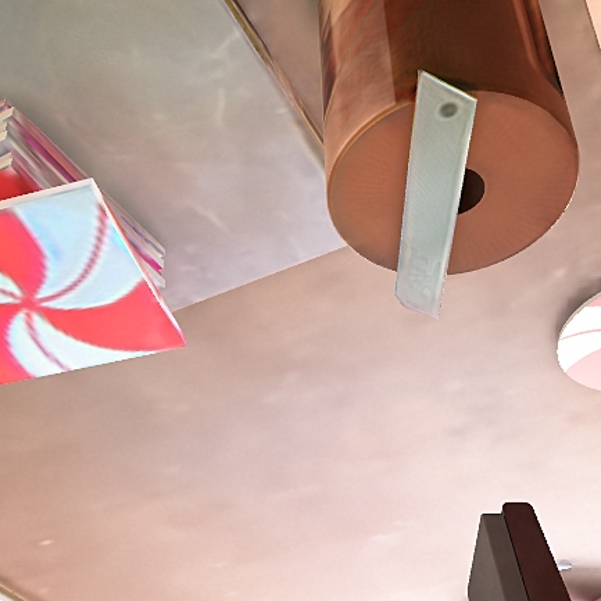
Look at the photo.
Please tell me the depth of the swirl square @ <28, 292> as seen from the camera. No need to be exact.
About 40 cm from the camera.
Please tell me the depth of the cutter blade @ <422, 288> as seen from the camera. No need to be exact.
About 34 cm from the camera.
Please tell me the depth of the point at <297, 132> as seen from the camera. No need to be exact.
About 39 cm from the camera.
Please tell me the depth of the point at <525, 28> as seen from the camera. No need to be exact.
About 31 cm from the camera.
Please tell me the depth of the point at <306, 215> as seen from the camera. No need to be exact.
About 43 cm from the camera.
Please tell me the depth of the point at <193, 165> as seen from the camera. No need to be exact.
About 40 cm from the camera.
